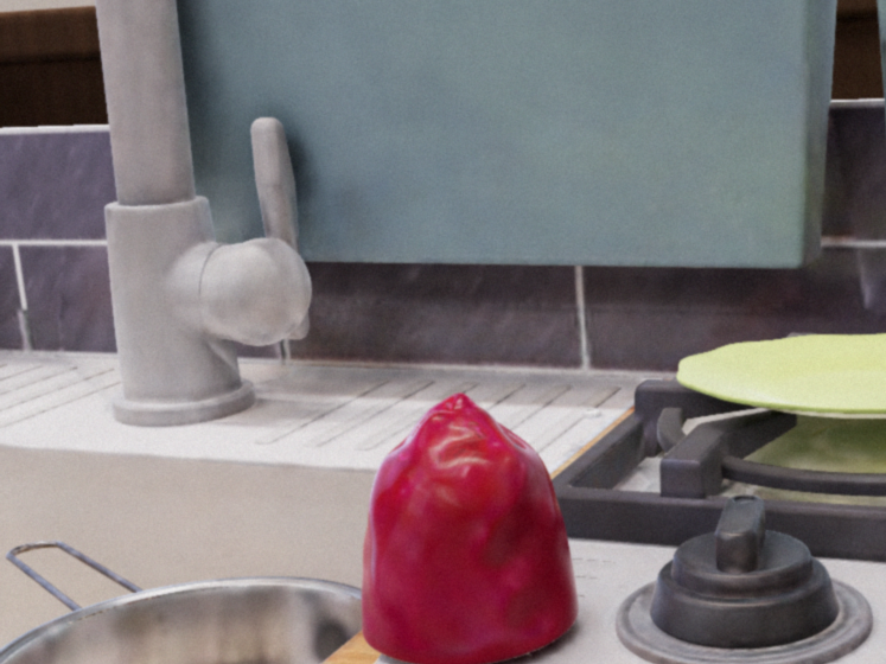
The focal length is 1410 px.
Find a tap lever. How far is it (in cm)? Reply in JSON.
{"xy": [267, 286], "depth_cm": 46.6}
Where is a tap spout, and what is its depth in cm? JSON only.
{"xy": [150, 1], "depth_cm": 46.0}
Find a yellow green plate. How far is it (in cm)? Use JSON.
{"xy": [877, 388], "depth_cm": 35.7}
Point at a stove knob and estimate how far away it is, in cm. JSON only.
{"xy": [730, 566], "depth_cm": 25.8}
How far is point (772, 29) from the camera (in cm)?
42.0
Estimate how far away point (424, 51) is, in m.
0.461
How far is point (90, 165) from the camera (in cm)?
56.8
